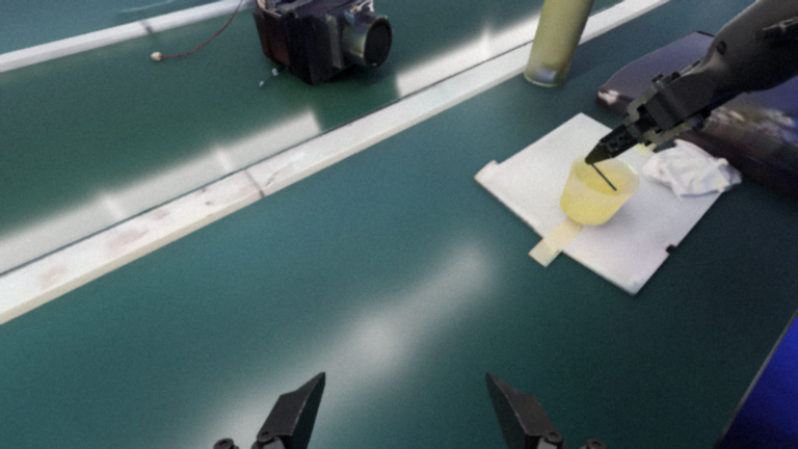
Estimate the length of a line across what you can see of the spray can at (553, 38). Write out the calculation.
Real size: about 6.2 cm
Edge pixels: (535, 32), (577, 46)
Apparent size = sqrt((577 - 535)^2 + (46 - 32)^2) = 44 px
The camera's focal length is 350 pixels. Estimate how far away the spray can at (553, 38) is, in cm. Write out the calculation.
Distance = focal length * real size / apparent size = 350 * 6.2 / 44 = 49.3 cm
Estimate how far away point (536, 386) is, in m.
0.267
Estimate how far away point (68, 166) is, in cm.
42.5
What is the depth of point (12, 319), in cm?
30.1
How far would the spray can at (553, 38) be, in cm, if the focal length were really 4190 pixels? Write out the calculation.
Distance = focal length * real size / apparent size = 4190 * 6.2 / 44 = 590.4 cm
